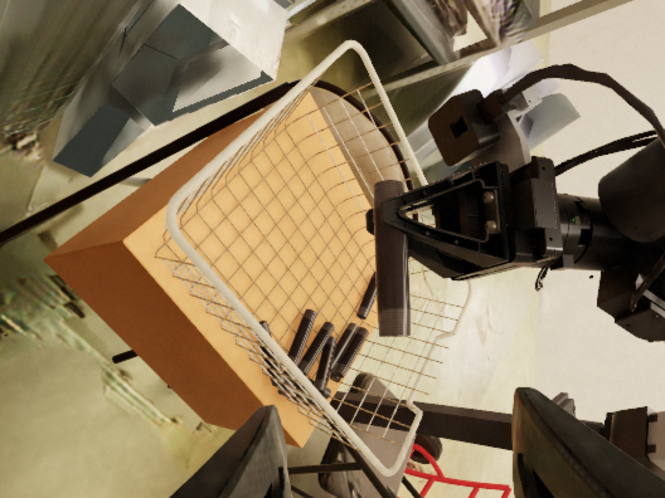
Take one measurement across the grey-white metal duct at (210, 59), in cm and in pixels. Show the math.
True span ≈ 20.4 cm
Endpoints: (146, 10), (249, 90)
Span in pixels = √((249 - 146)² + (90 - 10)²) = 130 px
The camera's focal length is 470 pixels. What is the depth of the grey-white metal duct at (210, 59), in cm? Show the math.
Distance = focal length × true span / span in pixels = 470 × 20.4 / 130 = 73.8 cm
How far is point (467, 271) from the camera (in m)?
0.329
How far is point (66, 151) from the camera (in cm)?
114.9
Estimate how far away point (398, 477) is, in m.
1.481
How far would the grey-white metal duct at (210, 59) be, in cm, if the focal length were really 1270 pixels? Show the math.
Distance = focal length × true span / span in pixels = 1270 × 20.4 / 130 = 199.3 cm
